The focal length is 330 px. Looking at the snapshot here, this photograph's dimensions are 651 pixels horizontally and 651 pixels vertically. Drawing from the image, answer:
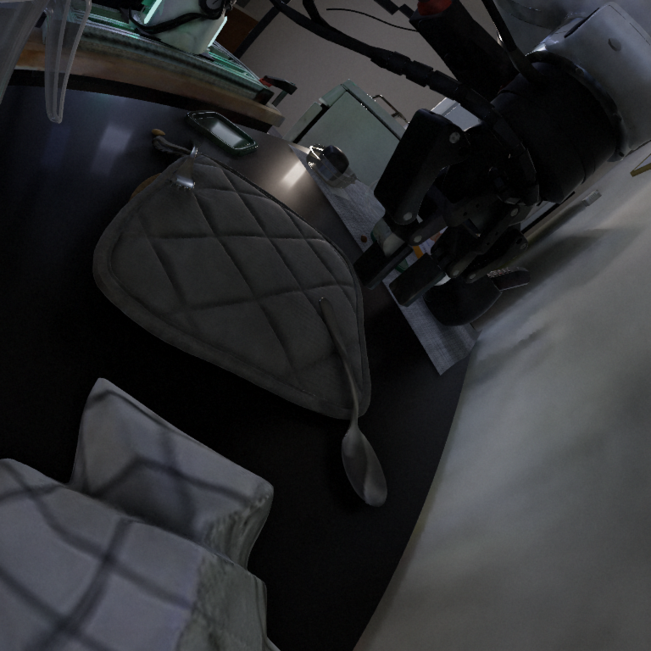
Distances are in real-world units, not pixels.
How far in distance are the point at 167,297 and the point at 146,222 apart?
5.6cm

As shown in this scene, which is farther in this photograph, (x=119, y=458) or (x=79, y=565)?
(x=119, y=458)

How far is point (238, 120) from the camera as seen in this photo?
23.91 inches

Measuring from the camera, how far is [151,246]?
0.16 m

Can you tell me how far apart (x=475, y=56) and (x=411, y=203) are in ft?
0.43

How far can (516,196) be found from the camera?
5.21 inches

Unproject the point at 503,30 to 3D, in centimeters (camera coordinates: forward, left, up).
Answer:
(8.7, -7.8, 12.8)

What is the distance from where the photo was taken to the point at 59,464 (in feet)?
0.30

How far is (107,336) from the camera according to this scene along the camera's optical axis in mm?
137

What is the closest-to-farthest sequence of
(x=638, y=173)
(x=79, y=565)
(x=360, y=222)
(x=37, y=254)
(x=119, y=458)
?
(x=79, y=565), (x=119, y=458), (x=37, y=254), (x=360, y=222), (x=638, y=173)

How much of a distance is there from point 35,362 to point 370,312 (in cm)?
30.4

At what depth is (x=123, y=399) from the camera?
0.362 feet

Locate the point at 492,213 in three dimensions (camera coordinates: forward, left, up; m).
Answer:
(0.175, -0.102, 0.069)

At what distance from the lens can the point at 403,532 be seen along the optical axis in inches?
7.76

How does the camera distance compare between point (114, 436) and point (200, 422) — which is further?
point (200, 422)

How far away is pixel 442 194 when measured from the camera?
16.7cm

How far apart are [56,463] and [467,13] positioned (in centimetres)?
32.5
